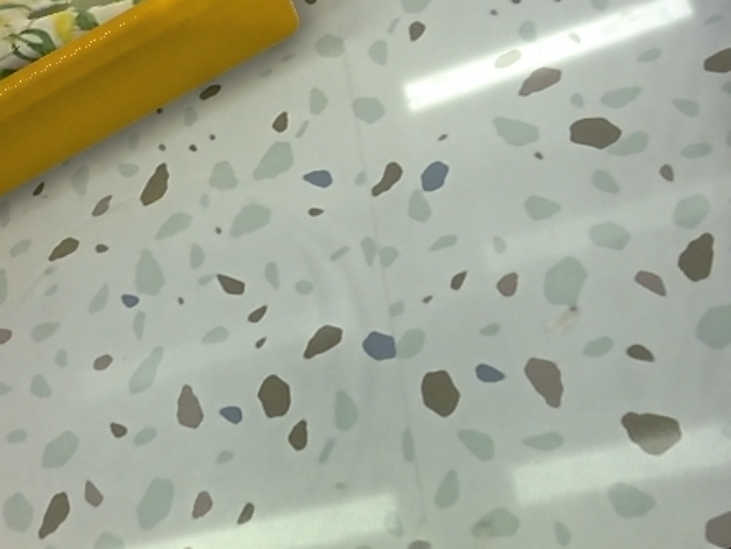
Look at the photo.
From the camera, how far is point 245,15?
about 349 mm

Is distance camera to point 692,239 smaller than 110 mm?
nope

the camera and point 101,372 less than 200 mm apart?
nope

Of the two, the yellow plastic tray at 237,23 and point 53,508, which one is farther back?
the yellow plastic tray at 237,23

